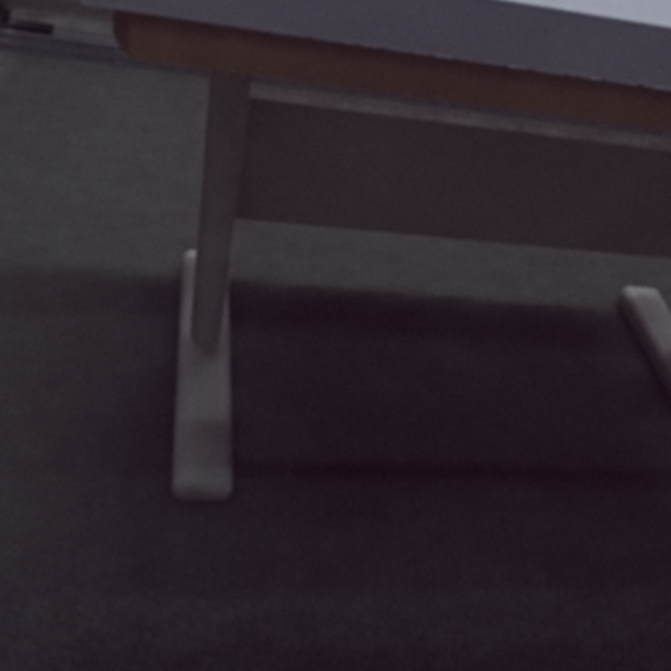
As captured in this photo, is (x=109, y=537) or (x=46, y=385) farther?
(x=46, y=385)

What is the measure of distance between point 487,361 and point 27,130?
815mm

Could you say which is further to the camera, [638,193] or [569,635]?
[638,193]

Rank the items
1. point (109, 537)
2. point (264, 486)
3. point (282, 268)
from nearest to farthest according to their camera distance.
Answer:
point (109, 537), point (264, 486), point (282, 268)

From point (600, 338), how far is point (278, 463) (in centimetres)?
55.5

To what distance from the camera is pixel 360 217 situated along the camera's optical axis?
0.80 metres

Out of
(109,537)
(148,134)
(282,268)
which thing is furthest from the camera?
(148,134)

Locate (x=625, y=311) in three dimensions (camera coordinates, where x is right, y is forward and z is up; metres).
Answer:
(0.450, 1.126, 0.036)

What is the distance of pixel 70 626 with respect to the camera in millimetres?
636

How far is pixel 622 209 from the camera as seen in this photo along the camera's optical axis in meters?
0.83

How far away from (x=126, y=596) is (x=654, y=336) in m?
0.81

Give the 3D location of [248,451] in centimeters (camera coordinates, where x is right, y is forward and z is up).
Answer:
(-10.0, 80.9, -13.3)

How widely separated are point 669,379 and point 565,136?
43.9 centimetres

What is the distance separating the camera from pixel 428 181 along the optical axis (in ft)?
2.53

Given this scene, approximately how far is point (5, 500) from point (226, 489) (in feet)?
0.73

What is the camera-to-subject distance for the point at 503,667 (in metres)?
0.69

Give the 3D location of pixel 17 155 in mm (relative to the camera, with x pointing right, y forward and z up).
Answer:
(-492, 1107, 278)

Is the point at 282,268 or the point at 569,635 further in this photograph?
the point at 282,268

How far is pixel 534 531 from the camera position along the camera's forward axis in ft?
2.67

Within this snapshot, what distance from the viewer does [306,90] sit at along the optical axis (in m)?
1.44

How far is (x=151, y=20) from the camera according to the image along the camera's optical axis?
219 mm

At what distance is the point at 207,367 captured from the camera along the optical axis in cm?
84.3

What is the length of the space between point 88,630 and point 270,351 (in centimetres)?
40.7
